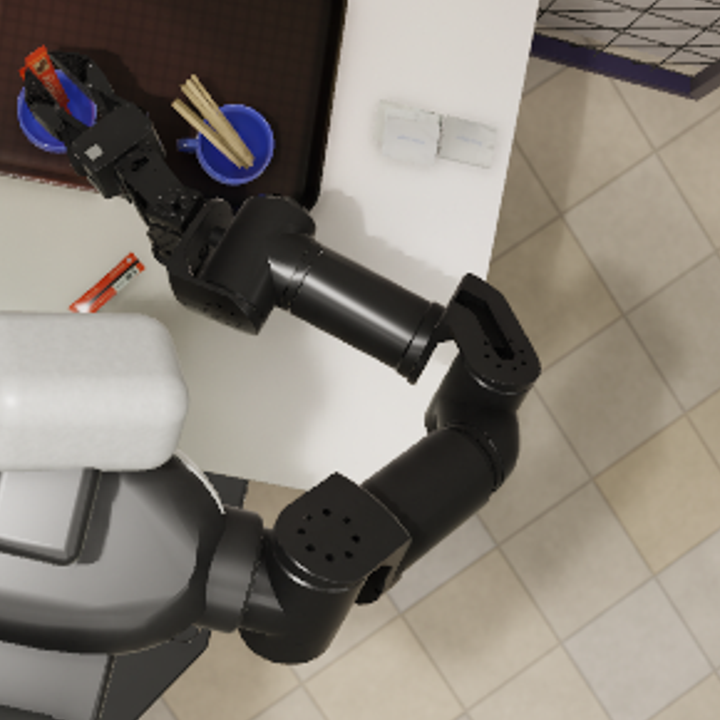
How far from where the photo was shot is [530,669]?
2696mm

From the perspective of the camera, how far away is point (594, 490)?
2735 mm

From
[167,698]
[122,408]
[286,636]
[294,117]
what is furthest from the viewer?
[167,698]

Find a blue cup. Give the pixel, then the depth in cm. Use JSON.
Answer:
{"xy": [252, 135], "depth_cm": 189.7}

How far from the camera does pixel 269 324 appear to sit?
6.259 ft

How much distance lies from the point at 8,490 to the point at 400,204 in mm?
889

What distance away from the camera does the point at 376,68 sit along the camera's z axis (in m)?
1.95

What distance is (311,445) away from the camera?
6.263ft

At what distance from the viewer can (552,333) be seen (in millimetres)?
2736

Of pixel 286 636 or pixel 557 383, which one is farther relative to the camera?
pixel 557 383

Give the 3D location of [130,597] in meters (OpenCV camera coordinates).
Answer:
(-0.179, 0.185, 1.250)

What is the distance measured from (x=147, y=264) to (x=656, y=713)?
134.3cm

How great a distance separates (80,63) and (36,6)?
208mm

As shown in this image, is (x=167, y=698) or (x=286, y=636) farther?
(x=167, y=698)

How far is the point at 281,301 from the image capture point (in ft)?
5.14

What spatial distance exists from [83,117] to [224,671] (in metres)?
1.08

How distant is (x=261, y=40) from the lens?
75.66 inches

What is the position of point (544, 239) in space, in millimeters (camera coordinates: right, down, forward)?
(310, -201, 2742)
